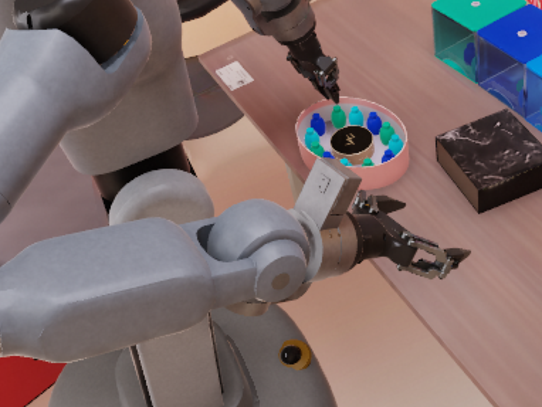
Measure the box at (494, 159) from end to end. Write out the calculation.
Physical span ≈ 14.6 cm
Endpoints: (450, 178), (539, 141)
Apparent span = √((539 - 450)² + (178 - 141)²) = 96 px
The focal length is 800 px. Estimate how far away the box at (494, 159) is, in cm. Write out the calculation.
Distance from the camera = focal length × physical span / apparent span = 800 × 14.6 / 96 = 121.7 cm
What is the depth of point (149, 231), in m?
0.715
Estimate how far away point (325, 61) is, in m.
1.268
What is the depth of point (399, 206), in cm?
98.5
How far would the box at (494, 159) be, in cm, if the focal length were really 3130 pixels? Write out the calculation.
Distance from the camera = focal length × physical span / apparent span = 3130 × 14.6 / 96 = 476.0 cm
